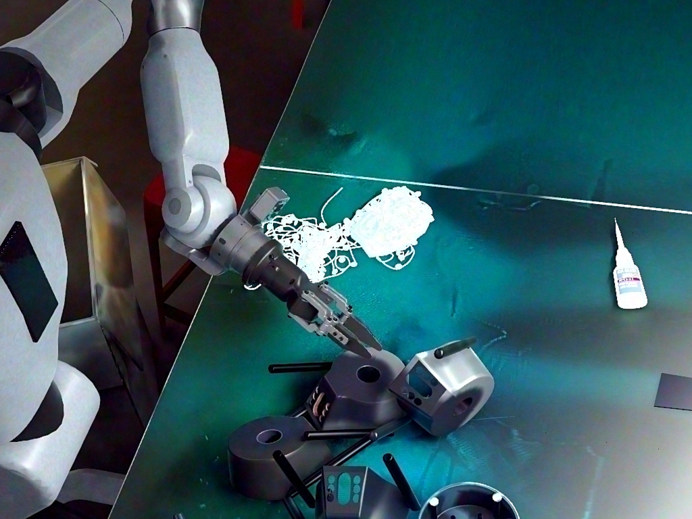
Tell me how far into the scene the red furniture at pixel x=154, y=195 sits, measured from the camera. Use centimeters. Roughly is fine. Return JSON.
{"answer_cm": 227}
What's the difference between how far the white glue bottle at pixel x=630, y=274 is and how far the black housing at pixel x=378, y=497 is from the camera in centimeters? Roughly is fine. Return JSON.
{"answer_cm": 30}
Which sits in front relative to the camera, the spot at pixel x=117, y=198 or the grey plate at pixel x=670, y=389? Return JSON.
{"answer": "grey plate at pixel x=670, y=389"}
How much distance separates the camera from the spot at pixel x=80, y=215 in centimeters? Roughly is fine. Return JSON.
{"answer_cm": 225}
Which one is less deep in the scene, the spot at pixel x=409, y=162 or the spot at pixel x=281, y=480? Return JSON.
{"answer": "spot at pixel x=281, y=480"}
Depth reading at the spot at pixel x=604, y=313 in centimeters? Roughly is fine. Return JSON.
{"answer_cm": 157}
